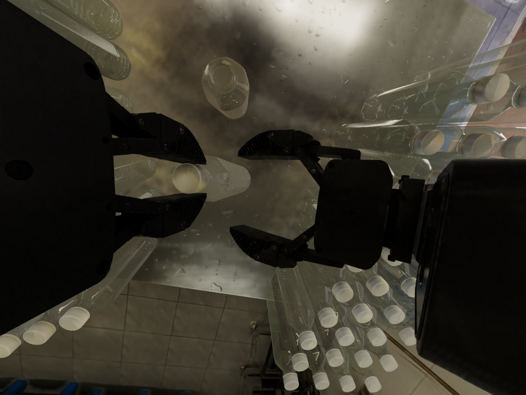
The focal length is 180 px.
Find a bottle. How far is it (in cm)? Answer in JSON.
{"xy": [436, 97], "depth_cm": 24.9}
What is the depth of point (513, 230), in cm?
3.3
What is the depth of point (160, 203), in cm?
11.9
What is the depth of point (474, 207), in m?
0.04
